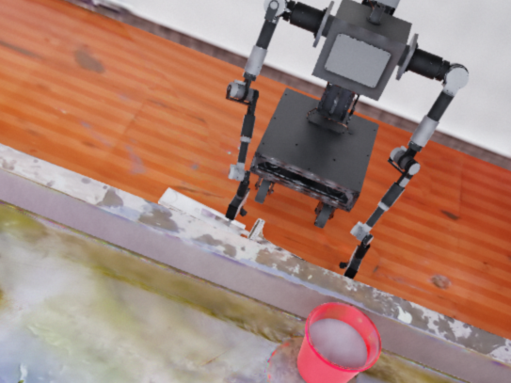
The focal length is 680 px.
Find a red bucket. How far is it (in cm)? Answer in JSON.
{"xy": [325, 348], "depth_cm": 267.6}
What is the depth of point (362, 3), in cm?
280.8
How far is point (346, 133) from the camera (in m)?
3.268
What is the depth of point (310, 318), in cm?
264.4
